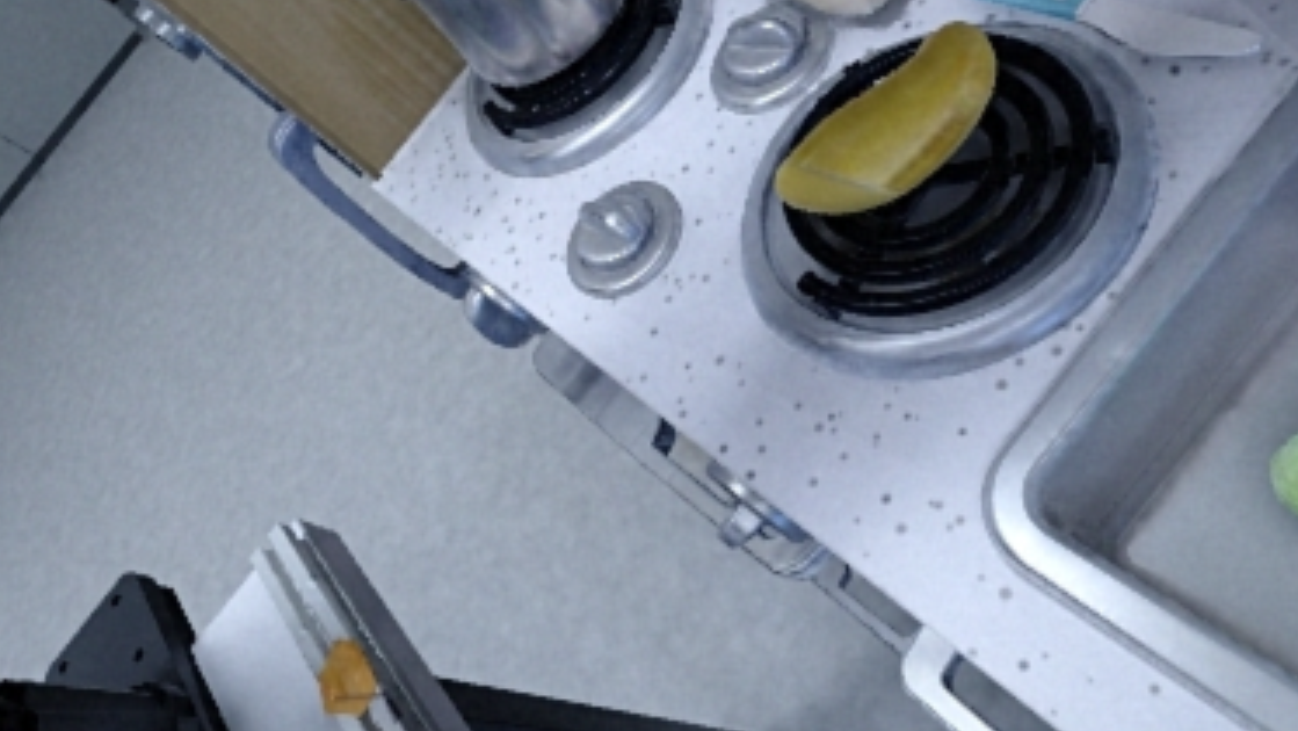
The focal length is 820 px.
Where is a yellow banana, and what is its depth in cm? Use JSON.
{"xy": [882, 130], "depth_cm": 23.6}
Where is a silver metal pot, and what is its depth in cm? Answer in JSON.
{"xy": [527, 12], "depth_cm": 33.4}
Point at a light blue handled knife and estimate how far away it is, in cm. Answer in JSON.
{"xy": [1170, 40], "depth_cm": 25.4}
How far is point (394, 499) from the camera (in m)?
1.229
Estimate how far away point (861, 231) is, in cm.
26.3
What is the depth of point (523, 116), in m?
0.368
